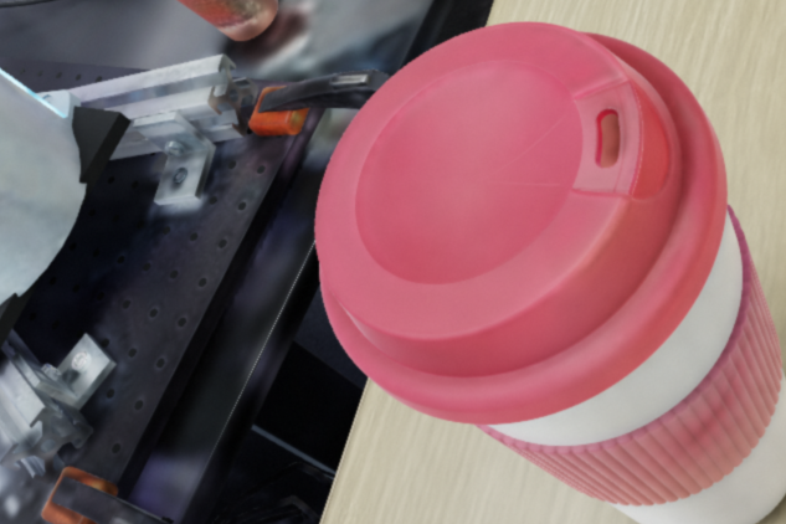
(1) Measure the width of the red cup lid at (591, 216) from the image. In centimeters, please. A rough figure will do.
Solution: 9 centimetres
